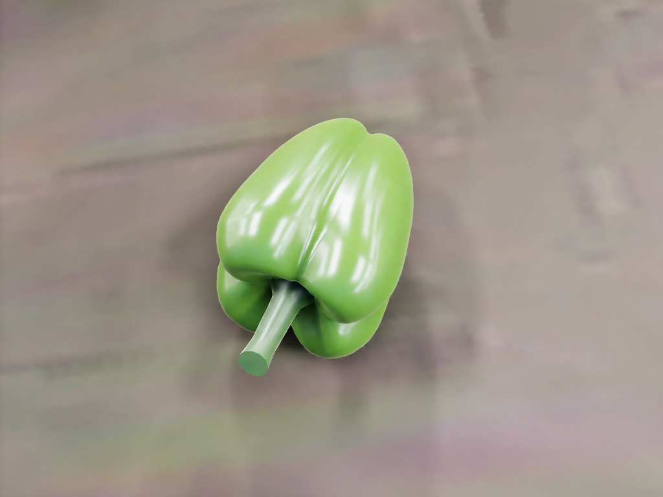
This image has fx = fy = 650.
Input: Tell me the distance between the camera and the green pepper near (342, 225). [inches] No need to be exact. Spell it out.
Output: five inches
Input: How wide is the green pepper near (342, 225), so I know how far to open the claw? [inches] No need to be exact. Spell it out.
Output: two inches
